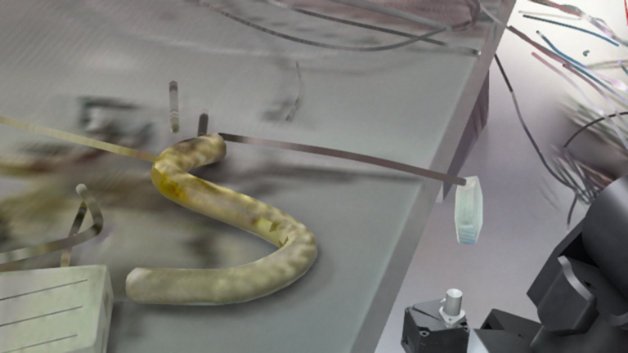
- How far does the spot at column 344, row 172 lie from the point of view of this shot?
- It's 385 millimeters away.
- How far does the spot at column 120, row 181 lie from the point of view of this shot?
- It's 388 millimeters away.
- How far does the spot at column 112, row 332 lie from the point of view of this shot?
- It's 320 millimeters away.
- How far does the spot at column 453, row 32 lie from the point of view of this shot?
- It's 473 millimeters away.
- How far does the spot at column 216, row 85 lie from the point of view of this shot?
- It's 445 millimeters away.
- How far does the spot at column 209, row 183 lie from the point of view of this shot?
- It's 360 millimeters away.
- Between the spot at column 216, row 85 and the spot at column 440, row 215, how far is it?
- Around 612 millimeters.
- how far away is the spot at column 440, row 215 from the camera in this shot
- Around 1036 millimeters.
